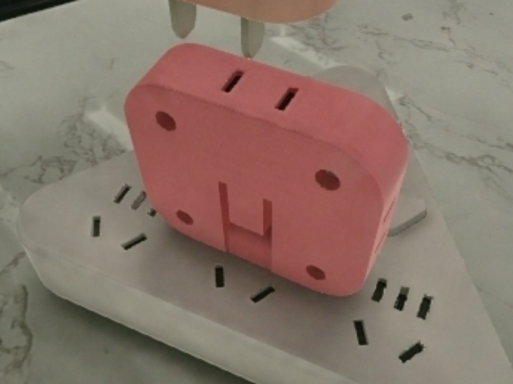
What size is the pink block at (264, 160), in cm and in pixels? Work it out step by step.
True span ≈ 6.5 cm
Endpoints: (125, 101), (392, 215)
Apparent span = √((392 − 125)² + (215 − 101)²) = 290 px
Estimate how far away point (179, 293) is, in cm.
16.1
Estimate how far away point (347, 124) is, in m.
0.11
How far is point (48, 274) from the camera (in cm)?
18.2
